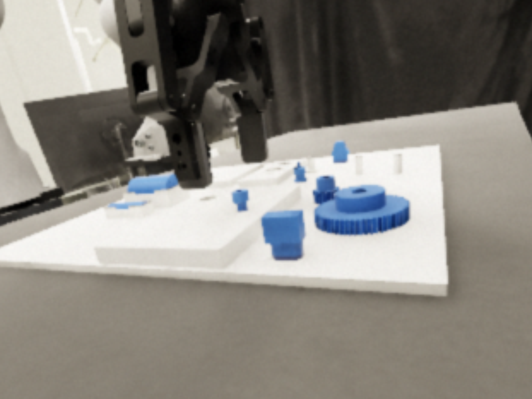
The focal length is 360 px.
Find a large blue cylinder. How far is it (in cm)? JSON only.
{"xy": [168, 180], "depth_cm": 38.5}
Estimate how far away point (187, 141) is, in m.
0.203
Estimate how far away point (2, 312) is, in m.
0.221
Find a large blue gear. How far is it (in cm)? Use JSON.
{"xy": [351, 211], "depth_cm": 23.1}
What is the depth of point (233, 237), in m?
0.217
